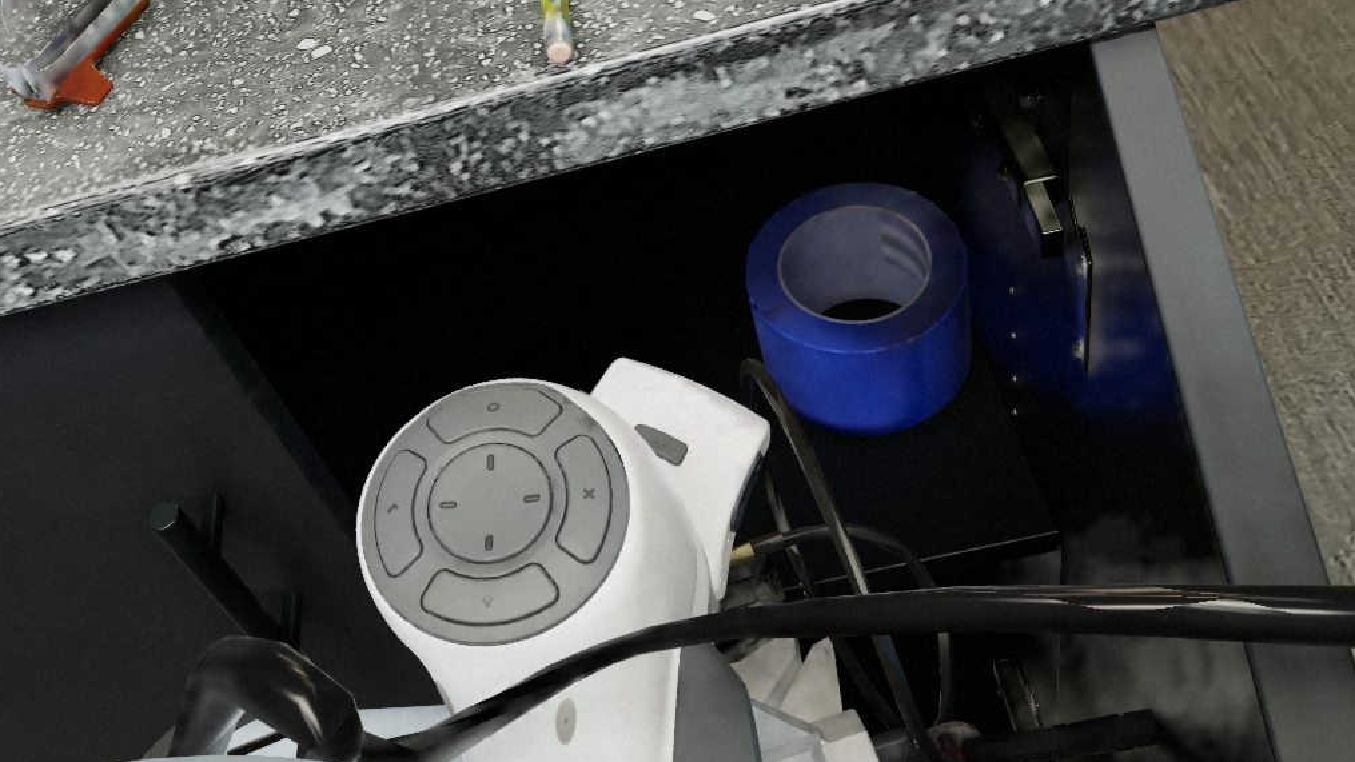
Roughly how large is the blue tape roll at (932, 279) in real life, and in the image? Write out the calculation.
Physical size ≈ 13.1 cm
Edges: (853, 182), (863, 436)
Apparent size = sqrt((863 - 853)^2 + (436 - 182)^2) = 254 px
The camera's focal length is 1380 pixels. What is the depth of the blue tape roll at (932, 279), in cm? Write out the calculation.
Depth = focal length * physical size / apparent size = 1380 * 13.1 / 254 = 71.2 cm
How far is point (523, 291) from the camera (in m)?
0.84
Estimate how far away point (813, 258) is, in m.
0.73
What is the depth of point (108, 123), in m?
0.41
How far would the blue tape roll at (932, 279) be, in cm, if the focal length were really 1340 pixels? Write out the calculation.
Depth = focal length * physical size / apparent size = 1340 * 13.1 / 254 = 69.1 cm
